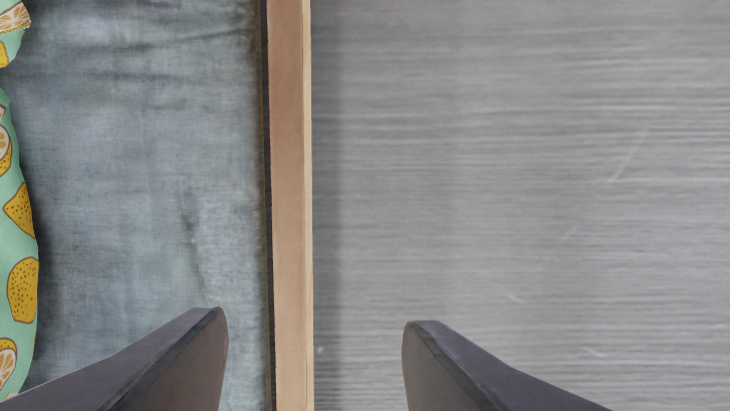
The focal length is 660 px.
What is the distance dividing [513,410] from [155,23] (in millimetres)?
171

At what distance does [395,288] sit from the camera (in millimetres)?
316

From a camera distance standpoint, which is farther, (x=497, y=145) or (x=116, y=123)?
(x=497, y=145)

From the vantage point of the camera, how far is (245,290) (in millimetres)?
225

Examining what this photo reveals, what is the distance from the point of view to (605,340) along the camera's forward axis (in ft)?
1.074

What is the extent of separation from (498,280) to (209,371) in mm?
225

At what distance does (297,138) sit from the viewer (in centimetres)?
18.4

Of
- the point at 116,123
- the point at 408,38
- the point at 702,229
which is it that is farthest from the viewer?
the point at 702,229

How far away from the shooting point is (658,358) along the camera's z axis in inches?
13.02

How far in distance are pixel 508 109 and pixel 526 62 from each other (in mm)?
21

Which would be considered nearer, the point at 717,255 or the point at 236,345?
the point at 236,345

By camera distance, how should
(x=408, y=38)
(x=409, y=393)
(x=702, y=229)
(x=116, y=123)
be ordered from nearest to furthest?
(x=409, y=393) → (x=116, y=123) → (x=408, y=38) → (x=702, y=229)

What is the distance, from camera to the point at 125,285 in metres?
0.227

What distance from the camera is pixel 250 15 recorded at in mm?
203

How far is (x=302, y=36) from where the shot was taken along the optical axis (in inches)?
6.97

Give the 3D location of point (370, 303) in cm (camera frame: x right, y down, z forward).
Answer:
(0.2, 4.7, 31.8)

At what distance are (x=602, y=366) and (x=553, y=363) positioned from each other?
0.024 m

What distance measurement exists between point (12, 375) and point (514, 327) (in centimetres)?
21.8

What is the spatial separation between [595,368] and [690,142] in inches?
4.53

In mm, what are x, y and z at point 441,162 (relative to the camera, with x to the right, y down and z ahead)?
(34, -19, 301)

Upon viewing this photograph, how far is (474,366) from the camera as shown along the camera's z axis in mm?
89

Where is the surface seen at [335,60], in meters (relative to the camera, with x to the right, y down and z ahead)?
(-0.013, -0.063, 0.288)

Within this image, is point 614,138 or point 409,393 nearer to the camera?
point 409,393
